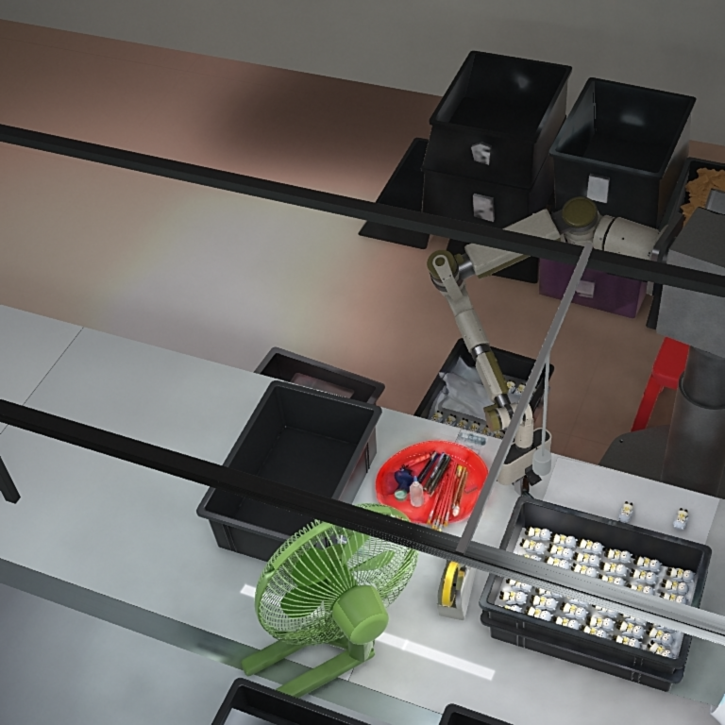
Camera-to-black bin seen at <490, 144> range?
In this image, the depth of the black bin seen at <490, 144> is roughly 4.17 m.
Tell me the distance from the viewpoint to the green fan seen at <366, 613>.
Relative to the camera, the green fan seen at <366, 613> sits at a depth of 2.44 m.
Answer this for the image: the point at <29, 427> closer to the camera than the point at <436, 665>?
yes
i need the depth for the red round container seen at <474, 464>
The red round container seen at <474, 464> appears at a camera distance of 3.03 m.
